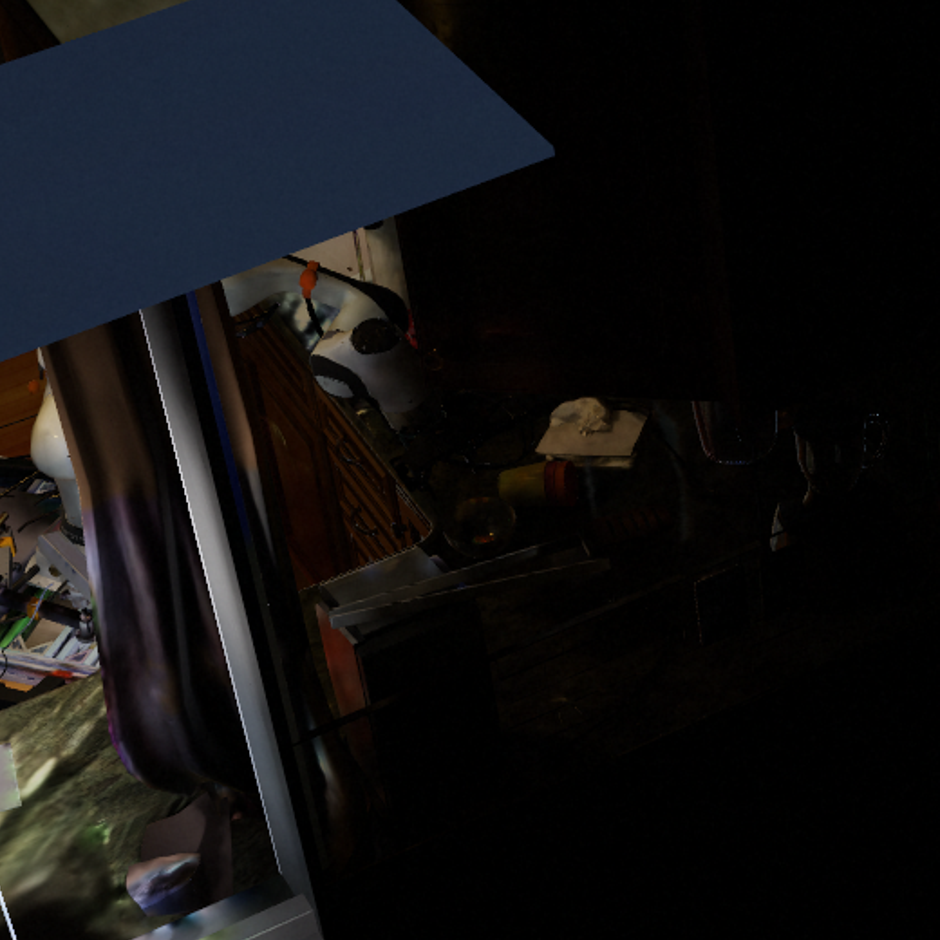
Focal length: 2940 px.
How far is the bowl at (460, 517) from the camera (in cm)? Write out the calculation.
Physical size ≈ 11.7 cm
Opposite edges: (442, 527), (514, 527)
Size in the image = 514 - 442 = 72 px
Distance = focal length * physical size / size in the image = 2940 * 11.7 / 72 = 477.8 cm
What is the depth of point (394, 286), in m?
5.181
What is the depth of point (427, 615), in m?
4.111
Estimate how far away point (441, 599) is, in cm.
410.1
